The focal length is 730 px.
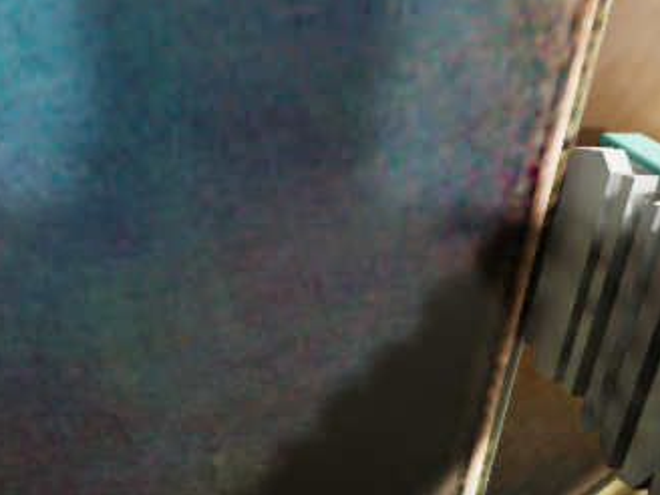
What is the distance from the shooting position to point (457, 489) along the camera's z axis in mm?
96

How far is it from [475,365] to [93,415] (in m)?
0.045

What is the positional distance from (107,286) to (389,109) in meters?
0.034

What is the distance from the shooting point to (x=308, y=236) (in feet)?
0.255

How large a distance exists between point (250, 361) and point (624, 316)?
3.8 centimetres

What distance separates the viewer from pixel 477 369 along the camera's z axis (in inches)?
3.48

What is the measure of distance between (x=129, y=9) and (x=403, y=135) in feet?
0.094

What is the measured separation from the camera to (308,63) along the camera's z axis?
70 mm

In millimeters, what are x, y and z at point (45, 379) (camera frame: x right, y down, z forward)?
(-33, 15, 80)

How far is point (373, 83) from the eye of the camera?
0.072m

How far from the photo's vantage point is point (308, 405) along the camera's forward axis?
8.7cm

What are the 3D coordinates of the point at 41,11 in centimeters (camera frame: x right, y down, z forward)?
(-2.6, -2.1, 6.4)

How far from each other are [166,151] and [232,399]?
0.031m

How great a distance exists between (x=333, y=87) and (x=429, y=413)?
4.1cm

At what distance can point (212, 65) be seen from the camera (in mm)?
69

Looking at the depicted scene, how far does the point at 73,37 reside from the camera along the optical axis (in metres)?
0.066

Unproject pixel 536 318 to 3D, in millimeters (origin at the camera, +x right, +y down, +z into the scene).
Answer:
(22, 8, 85)

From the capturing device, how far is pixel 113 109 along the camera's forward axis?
6.9cm
